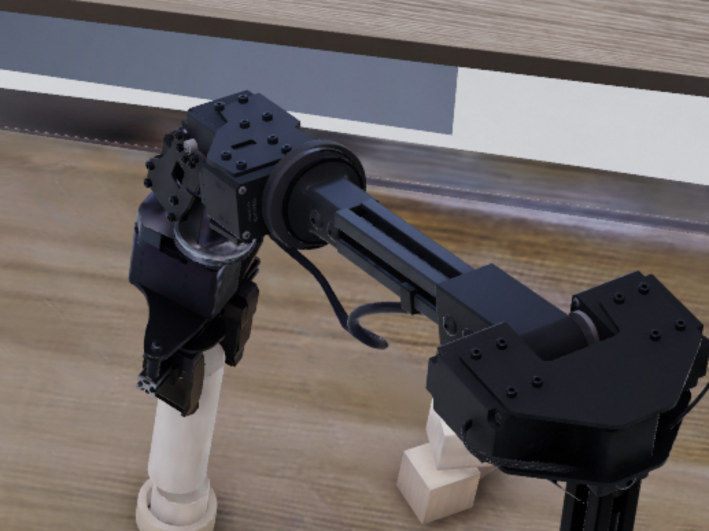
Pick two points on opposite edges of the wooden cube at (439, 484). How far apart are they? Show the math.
True size ≈ 4.0 cm
Opposite edges: (426, 443), (450, 514)
Size in the image = √((450 − 426)² + (514 − 443)²) = 75 px
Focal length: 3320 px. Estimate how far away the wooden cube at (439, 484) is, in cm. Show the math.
Depth = focal length × true size / size in the image = 3320 × 4.0 / 75 = 177.1 cm
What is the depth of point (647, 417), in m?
1.254
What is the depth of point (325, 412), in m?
1.774
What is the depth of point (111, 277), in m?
1.827
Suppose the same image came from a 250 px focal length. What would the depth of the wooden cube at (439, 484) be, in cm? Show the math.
Depth = focal length × true size / size in the image = 250 × 4.0 / 75 = 13.3 cm
